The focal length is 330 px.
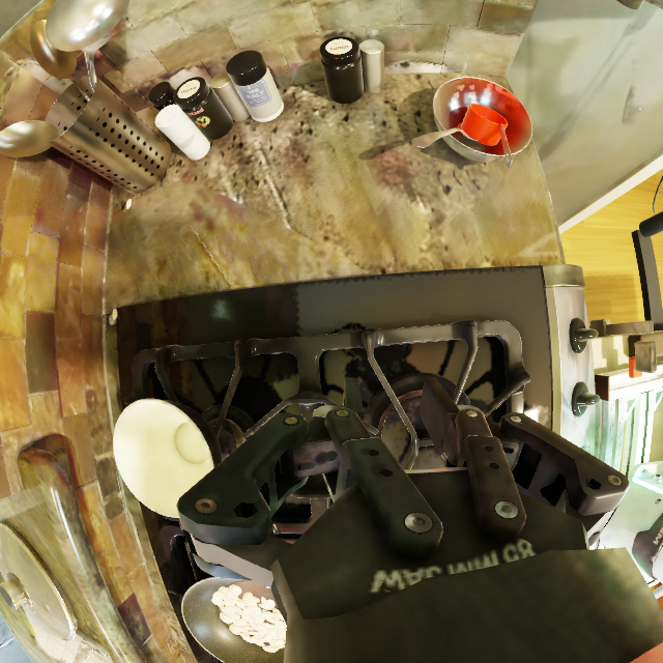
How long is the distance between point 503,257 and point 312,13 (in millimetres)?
365

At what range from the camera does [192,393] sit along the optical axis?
38.3 centimetres

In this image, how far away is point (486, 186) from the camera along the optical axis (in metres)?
0.351

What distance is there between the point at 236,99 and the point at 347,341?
1.120 feet

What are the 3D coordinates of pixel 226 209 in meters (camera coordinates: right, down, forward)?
(-0.133, -0.154, 0.391)

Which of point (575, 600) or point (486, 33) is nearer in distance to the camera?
point (575, 600)

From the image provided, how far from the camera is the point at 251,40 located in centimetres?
29.2

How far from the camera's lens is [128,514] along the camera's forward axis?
39.8cm

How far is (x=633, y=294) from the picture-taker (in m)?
1.116

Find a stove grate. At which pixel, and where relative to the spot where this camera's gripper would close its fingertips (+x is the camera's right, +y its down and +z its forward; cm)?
[308,372], offset (-5.3, 1.0, 17.0)

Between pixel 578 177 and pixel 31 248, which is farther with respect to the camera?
pixel 578 177

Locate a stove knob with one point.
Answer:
(578, 326)

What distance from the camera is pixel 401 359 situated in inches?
13.99

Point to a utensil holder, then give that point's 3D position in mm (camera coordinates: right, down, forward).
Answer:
(92, 138), at (-273, -221, 268)

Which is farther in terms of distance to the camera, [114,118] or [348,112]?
[348,112]

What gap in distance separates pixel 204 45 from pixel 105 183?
0.264 meters

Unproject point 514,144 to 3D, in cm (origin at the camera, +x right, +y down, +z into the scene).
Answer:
(22.4, -22.9, 32.3)

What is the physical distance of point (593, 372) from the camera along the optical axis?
36.9cm

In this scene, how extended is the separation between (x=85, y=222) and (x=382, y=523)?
51.6cm

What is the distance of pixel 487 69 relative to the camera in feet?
1.123
